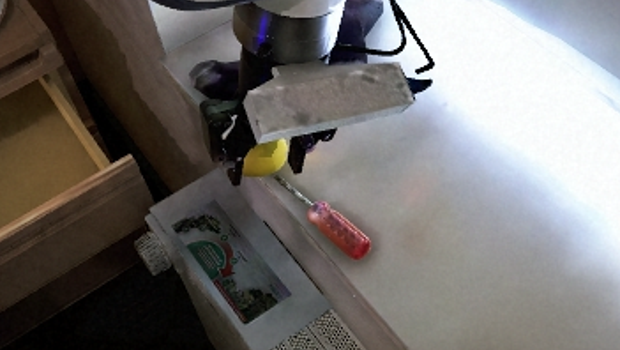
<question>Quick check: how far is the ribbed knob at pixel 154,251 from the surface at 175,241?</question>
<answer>4.0 cm</answer>
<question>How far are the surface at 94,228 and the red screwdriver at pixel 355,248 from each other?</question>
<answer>49.7 cm</answer>
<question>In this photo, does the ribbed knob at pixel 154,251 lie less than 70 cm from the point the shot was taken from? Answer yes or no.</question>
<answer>no</answer>
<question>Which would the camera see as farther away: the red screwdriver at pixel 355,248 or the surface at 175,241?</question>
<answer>the surface at 175,241</answer>
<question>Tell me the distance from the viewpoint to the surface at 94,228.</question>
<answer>115.2 cm</answer>
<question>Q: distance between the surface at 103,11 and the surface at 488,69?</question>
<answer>68.8 cm</answer>
